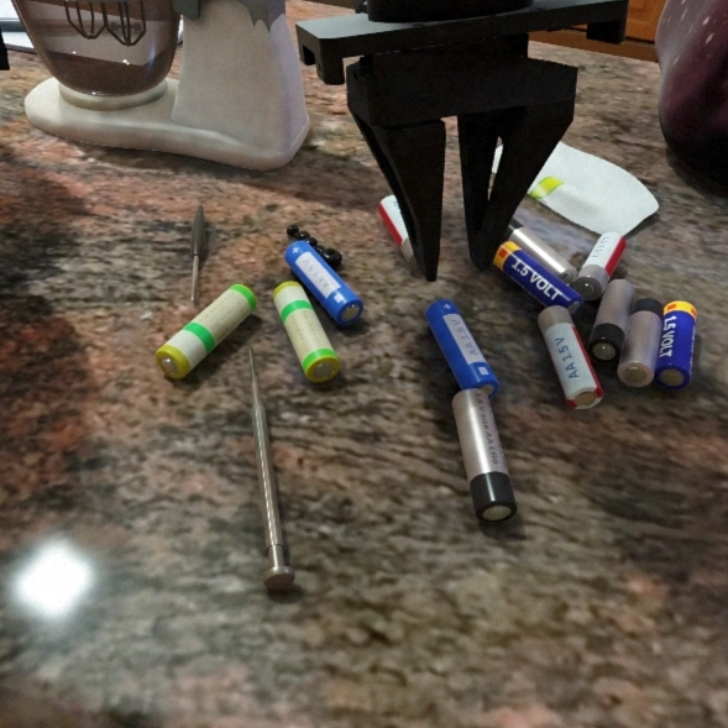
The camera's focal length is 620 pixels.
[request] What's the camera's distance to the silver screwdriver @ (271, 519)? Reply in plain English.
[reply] Relative to the camera, the silver screwdriver @ (271, 519) sits at a depth of 7.8in.
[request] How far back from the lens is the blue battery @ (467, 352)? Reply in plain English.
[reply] The estimated depth of the blue battery @ (467, 352) from the camera is 9.8in.
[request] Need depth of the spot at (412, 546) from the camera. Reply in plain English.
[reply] From the look of it, the spot at (412, 546) is 8.0in from the camera.
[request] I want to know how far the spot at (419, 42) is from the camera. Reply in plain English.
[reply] The range from the camera to the spot at (419, 42) is 7.2in.
